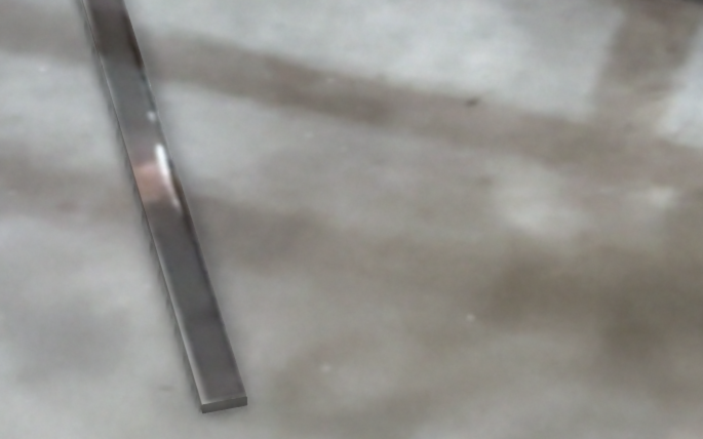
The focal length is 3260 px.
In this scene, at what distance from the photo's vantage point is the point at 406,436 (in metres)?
1.183

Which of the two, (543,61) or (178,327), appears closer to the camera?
(178,327)

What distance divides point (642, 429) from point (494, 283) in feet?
0.299

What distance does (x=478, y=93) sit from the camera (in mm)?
1317

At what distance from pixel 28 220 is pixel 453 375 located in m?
0.184

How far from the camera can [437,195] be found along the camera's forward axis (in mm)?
1274

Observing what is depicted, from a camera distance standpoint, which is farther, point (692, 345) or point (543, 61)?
point (543, 61)

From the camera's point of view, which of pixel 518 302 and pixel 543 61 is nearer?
pixel 518 302

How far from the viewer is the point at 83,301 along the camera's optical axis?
1234mm

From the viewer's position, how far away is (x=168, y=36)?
1.343m

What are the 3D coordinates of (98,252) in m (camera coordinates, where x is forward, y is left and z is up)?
(1.252, 0.097, -0.013)

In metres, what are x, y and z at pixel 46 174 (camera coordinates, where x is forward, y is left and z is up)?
(1.284, 0.120, 0.018)

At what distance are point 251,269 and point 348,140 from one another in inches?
3.21

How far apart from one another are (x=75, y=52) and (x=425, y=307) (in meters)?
0.204

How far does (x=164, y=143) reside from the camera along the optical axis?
50.76 inches

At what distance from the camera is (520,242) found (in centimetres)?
125.5

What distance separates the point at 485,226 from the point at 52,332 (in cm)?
17.3

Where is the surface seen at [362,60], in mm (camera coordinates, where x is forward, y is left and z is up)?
(1332, -5, 65)

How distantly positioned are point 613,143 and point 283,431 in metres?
0.200

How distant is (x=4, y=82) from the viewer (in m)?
1.324

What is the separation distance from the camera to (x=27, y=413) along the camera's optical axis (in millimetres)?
1192
